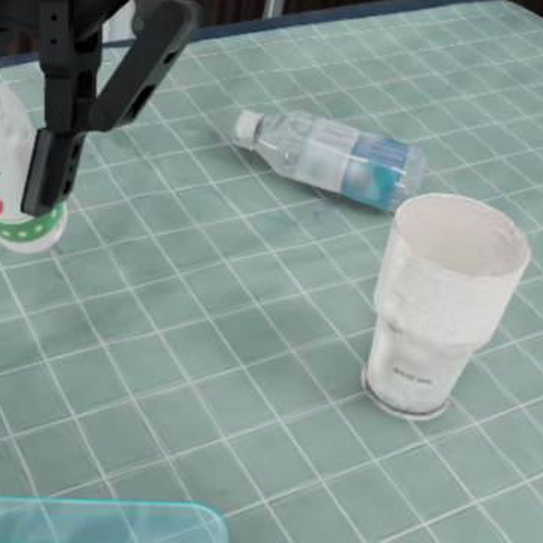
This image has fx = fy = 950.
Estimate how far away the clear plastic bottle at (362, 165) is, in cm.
77.0
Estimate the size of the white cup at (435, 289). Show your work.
True size ≈ 14.4 cm
Edge pixels: (379, 406), (479, 202)
Apparent size = √((479 - 379)² + (406 - 202)²) = 227 px
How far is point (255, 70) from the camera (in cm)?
94.6
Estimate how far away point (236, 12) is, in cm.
139.6
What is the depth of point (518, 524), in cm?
54.8
